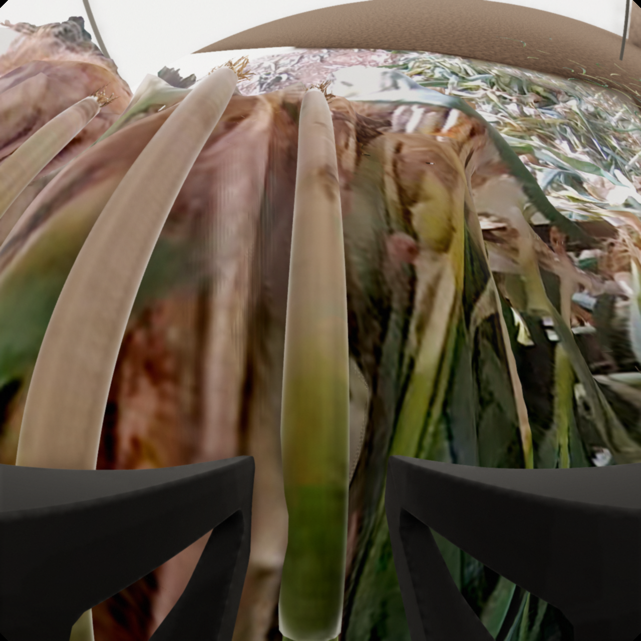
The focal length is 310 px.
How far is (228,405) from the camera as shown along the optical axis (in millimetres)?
69

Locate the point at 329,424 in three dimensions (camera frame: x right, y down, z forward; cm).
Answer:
(0.2, 2.4, 6.9)

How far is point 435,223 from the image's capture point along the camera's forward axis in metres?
0.178

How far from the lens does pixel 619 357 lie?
196 mm

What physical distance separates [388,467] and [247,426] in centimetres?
3.5

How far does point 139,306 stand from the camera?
3.22 inches

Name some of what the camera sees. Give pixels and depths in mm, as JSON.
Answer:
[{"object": "green onion", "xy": [35, 162], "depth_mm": 90}]

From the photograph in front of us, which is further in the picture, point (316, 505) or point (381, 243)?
point (381, 243)

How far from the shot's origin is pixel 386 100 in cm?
30.5

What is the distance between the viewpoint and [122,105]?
10.23 inches

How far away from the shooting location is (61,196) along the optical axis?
0.077 m

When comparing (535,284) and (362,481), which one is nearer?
(362,481)

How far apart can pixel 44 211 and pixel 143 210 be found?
5.3 centimetres

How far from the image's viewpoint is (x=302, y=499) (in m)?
0.061

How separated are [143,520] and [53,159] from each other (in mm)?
316

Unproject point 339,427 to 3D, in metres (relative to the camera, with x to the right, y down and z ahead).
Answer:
(0.004, 0.026, 0.071)

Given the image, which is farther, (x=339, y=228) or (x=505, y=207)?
(x=505, y=207)

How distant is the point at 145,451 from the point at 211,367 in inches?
1.28
